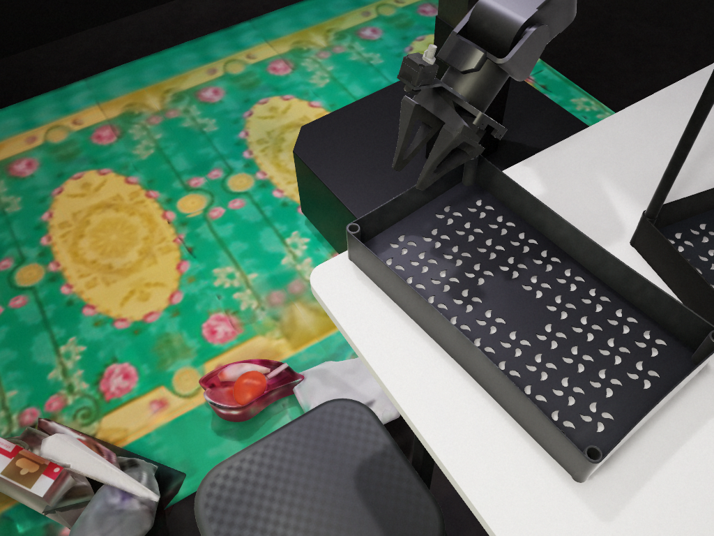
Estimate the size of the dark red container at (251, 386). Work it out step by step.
Real size ~ 17.9 cm
Opposite edges: (210, 406), (286, 363)
Size in pixels = sqrt((286 - 210)**2 + (406 - 363)**2) = 87 px
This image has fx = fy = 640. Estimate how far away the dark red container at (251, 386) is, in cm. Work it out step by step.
Distance = focal length * real size / size in pixels = 640 * 17.9 / 87 = 131.7 cm
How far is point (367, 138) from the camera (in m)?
1.505
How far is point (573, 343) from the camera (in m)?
0.644
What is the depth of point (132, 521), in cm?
107.9
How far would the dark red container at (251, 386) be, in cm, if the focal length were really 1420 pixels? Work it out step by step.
Distance = focal length * real size / size in pixels = 1420 * 17.9 / 87 = 292.2 cm
